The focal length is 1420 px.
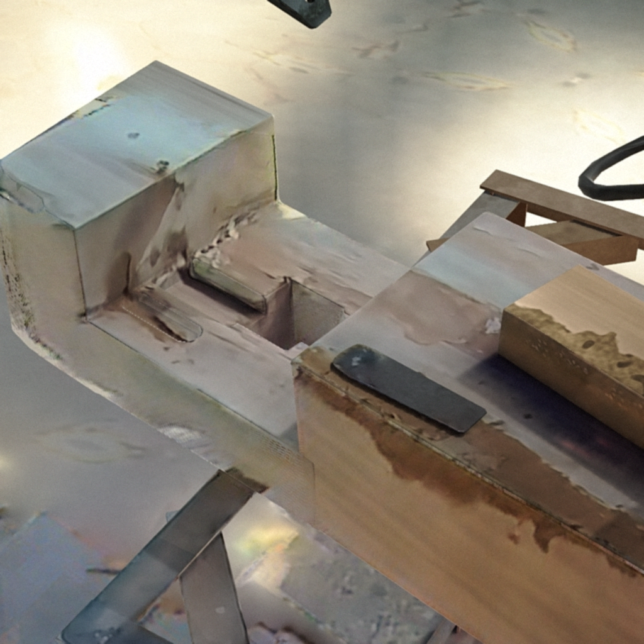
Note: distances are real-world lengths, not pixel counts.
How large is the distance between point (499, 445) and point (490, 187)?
44.4cm

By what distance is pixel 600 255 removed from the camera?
1.067 meters

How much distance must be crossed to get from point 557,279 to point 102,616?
1.022ft

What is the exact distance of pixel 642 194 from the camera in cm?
47.4

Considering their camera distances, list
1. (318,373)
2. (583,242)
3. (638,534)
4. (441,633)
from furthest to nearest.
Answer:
(441,633) → (583,242) → (318,373) → (638,534)

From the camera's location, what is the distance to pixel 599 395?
69.8 centimetres

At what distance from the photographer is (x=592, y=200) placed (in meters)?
1.091

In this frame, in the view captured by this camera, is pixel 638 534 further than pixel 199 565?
No

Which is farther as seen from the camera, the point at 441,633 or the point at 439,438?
the point at 441,633

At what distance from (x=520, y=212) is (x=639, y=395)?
470mm

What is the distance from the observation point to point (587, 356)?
697mm

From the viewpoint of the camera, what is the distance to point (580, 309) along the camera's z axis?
72.6 cm

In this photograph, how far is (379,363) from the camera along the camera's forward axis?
740 mm

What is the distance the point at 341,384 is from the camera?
73.2 centimetres

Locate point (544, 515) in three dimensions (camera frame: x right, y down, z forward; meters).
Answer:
(0.103, 0.090, 0.661)

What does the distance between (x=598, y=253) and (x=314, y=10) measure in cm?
42.2

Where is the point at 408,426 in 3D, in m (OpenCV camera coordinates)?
(0.043, 0.052, 0.707)

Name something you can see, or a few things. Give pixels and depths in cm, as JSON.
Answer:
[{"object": "dark blade", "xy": [392, 381], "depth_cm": 72.9}]
